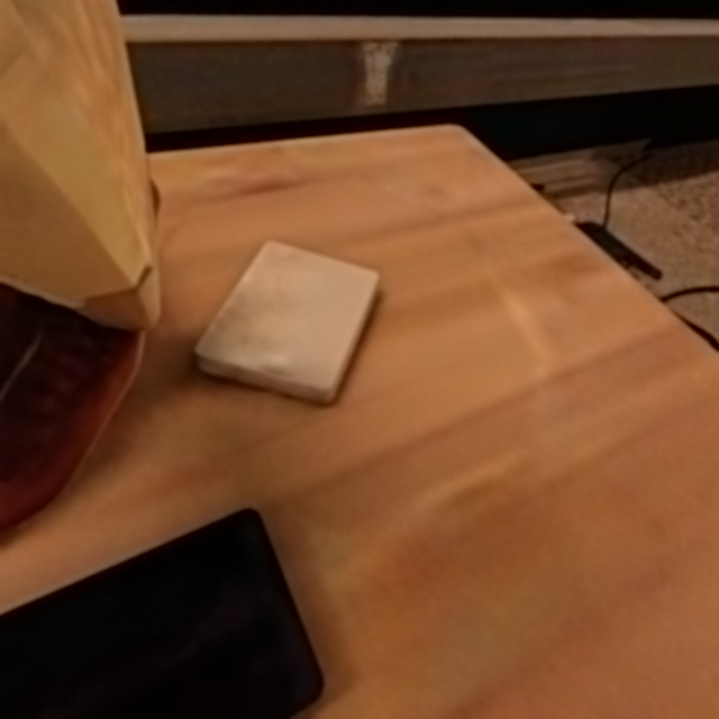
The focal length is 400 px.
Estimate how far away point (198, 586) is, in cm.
13.4
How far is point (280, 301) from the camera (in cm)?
22.5
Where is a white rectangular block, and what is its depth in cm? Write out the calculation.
Location: (327, 300)
Edge pixels: (225, 302), (355, 341)
Apparent span = √((355 − 225)² + (341 − 302)²) = 136 px
True span ≈ 7.5 cm
Distance from the camera = focal length × true span ÷ apparent span = 400 × 7.5 ÷ 136 = 22.1 cm
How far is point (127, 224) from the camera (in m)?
0.07
